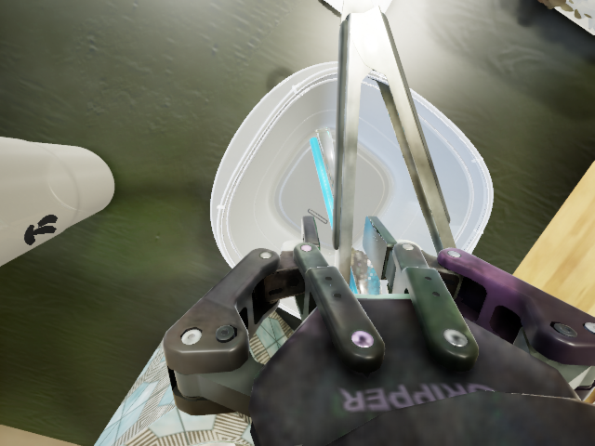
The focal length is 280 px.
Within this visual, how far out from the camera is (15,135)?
0.763 ft

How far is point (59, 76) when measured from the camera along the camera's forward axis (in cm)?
22.2

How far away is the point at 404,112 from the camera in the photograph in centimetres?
14.5

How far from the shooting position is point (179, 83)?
0.746 feet

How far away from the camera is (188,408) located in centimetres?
8.2

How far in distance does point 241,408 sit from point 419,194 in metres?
0.15

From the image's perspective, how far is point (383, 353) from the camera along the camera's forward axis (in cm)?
7.1

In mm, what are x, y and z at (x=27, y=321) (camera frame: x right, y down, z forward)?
(-273, 99, 280)

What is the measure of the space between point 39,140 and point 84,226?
79mm

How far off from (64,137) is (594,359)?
1.120 feet

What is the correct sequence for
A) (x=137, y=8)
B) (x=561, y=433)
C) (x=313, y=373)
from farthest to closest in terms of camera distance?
(x=137, y=8), (x=313, y=373), (x=561, y=433)

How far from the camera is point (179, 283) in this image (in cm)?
27.6

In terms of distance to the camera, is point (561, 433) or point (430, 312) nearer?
point (561, 433)

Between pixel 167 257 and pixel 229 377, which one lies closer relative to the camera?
pixel 229 377

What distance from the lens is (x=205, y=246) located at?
0.27 meters

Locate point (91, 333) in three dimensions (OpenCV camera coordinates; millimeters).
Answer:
(-213, 114, 287)

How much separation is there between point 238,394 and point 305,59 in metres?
0.24

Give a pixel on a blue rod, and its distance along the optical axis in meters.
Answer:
(320, 160), 0.228 meters
